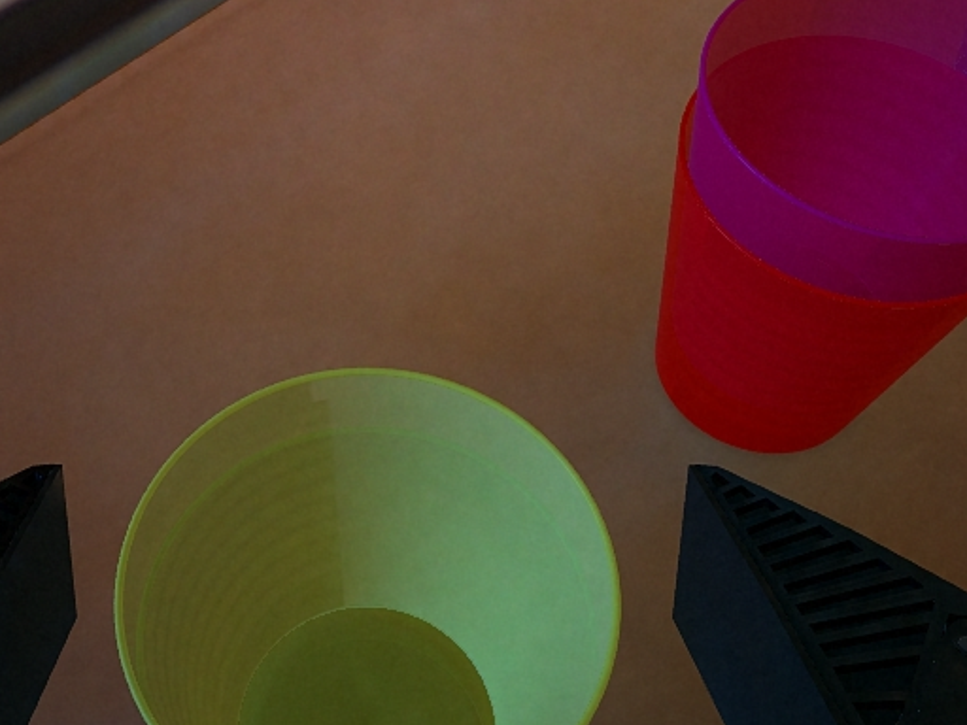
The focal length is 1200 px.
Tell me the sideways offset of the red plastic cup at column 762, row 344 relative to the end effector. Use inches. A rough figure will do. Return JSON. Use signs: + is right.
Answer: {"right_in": 3}
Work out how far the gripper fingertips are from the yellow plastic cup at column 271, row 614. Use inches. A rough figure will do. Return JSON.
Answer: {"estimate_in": 2}
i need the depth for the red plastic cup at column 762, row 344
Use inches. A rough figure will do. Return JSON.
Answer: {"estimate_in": 10}
